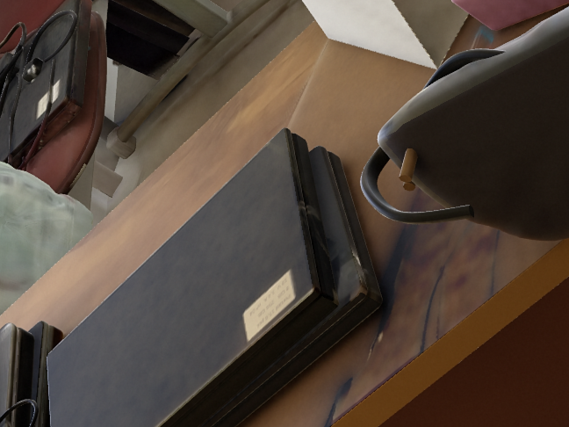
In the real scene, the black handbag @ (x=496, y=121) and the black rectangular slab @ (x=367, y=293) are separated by 1.0 ft, point to point.
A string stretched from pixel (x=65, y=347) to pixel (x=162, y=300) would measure 0.5 ft.
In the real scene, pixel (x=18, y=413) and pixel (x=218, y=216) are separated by 1.0 ft, point to point.
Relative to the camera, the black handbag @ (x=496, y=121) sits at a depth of 4.9 ft.
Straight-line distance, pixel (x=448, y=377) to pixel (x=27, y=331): 2.0 ft.
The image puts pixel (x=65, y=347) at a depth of 6.7 ft.
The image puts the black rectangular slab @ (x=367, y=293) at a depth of 5.7 ft.
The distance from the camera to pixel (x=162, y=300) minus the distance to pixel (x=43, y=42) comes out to -4.9 ft.
